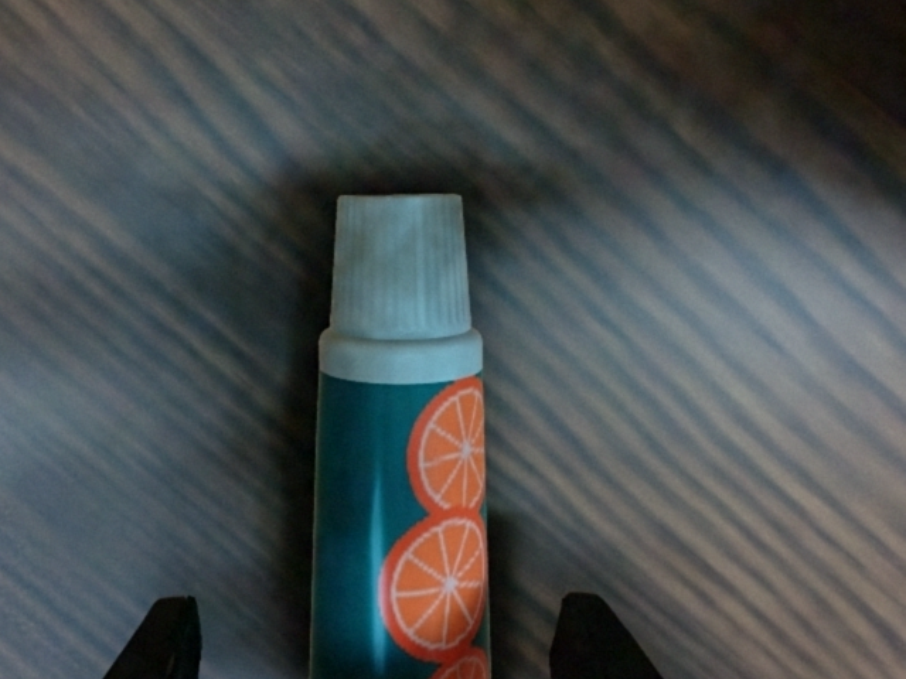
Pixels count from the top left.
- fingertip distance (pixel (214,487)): 33 millimetres
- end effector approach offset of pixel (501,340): 32 millimetres
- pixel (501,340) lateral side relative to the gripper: right
